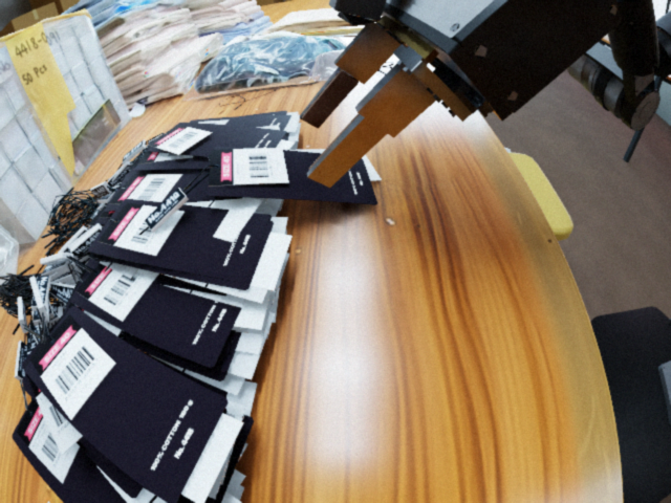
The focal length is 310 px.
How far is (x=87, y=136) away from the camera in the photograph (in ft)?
0.986

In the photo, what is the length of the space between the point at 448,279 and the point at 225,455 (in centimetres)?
14.0

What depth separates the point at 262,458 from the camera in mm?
112

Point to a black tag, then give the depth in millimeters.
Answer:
[235,173], 180 millimeters

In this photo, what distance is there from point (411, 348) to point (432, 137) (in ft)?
0.648

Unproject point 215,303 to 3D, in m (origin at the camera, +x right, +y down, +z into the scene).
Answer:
(-0.060, 0.026, 0.143)

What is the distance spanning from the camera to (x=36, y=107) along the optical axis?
200 mm

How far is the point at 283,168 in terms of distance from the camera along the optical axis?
7.55 inches

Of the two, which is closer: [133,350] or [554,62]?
[554,62]

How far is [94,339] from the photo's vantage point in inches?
4.38

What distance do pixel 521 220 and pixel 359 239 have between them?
0.382 feet

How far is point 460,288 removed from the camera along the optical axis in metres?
0.158

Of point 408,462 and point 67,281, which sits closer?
point 408,462

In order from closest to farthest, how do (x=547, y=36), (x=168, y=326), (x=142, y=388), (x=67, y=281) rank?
(x=547, y=36)
(x=142, y=388)
(x=168, y=326)
(x=67, y=281)

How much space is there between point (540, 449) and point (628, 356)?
2.430 ft

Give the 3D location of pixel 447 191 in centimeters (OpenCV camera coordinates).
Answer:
(8.1, -4.4, 20.9)

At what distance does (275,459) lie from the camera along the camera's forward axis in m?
0.112

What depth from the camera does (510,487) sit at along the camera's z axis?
90 millimetres
